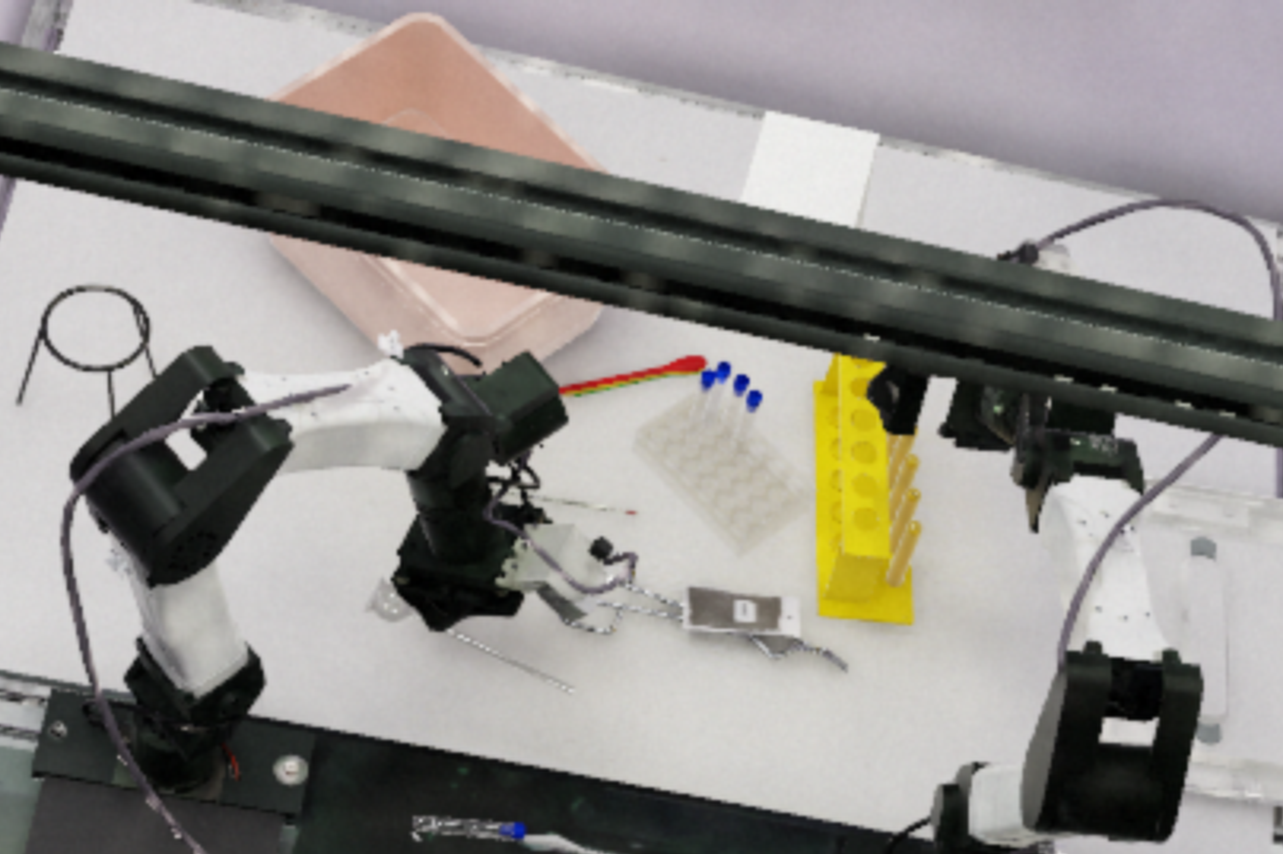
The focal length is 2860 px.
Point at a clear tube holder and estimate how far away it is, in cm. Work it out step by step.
Location: (687, 449)
Edges: (663, 409), (784, 529)
Apparent size = sqrt((784 - 663)^2 + (529 - 409)^2) = 170 px
Physical size ≈ 14.1 cm
Distance = focal length * physical size / apparent size = 2860 * 14.1 / 170 = 237.2 cm
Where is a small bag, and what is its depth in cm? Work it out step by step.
Location: (725, 604)
Edges: (683, 605), (799, 619)
Apparent size = sqrt((799 - 683)^2 + (619 - 605)^2) = 117 px
Physical size ≈ 9.4 cm
Distance = focal length * physical size / apparent size = 2860 * 9.4 / 117 = 229.8 cm
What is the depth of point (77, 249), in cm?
237.2
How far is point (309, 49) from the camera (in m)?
2.525
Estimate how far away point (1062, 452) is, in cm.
196.2
